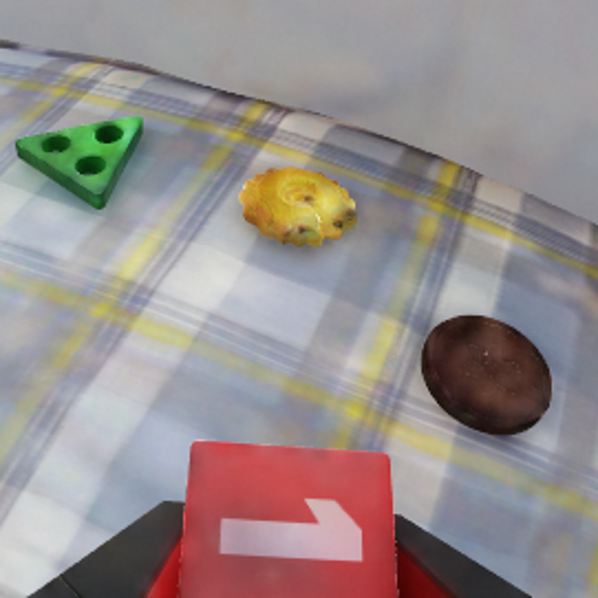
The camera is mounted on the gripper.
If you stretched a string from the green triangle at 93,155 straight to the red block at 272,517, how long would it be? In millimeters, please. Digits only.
210
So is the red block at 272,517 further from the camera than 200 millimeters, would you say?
No.
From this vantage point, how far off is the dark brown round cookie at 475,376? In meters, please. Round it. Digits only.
0.22
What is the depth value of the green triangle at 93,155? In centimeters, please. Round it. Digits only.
27
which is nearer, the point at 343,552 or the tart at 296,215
point at 343,552
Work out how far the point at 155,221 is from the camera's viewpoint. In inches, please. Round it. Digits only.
10
